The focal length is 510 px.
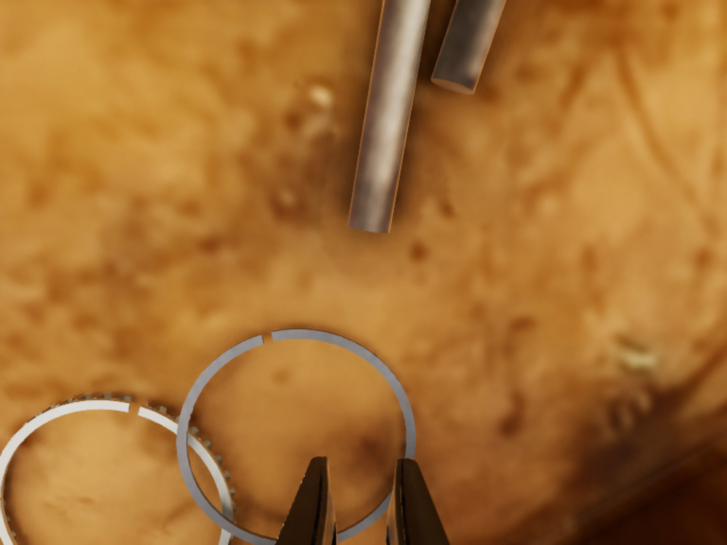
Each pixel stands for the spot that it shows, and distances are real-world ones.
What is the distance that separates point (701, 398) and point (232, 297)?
0.346ft

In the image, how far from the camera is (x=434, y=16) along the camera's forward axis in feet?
0.323

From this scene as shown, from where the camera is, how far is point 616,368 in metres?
0.112

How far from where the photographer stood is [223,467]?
11.8 cm

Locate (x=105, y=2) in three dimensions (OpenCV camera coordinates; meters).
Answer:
(-0.049, -0.052, 0.099)

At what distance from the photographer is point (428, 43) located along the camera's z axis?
0.099 meters

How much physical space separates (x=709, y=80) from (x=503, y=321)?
0.062 meters

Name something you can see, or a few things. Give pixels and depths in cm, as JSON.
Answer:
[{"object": "thin piston ring", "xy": [187, 472], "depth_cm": 11.2}, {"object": "dark grey bolt", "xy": [461, 69], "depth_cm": 9.0}, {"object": "toothed metal ring", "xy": [231, 488], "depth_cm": 11.9}]

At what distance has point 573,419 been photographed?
115 millimetres

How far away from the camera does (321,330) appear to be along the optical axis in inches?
4.33

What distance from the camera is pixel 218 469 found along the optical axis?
0.115 meters

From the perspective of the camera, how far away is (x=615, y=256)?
0.352 ft

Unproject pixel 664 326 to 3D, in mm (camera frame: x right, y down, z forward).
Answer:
(65, 12, 110)

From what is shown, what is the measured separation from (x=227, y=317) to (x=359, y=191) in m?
0.041

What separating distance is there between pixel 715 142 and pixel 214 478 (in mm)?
127
